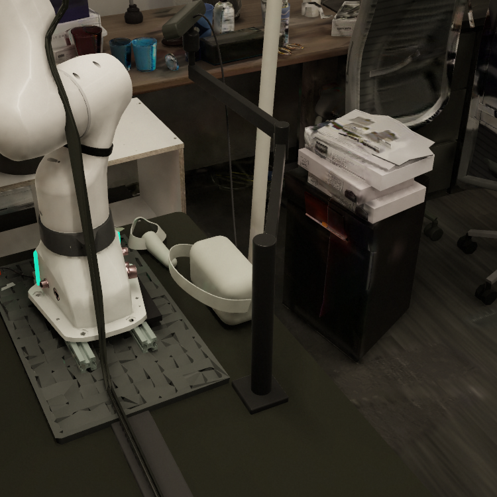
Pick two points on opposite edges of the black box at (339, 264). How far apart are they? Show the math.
True size ≈ 42.6 cm
Edge pixels: (284, 261), (415, 269)
Size in the image = √((415 − 284)² + (269 − 261)²) = 131 px
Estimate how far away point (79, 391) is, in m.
1.23
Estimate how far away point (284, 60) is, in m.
2.62
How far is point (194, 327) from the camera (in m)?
1.38
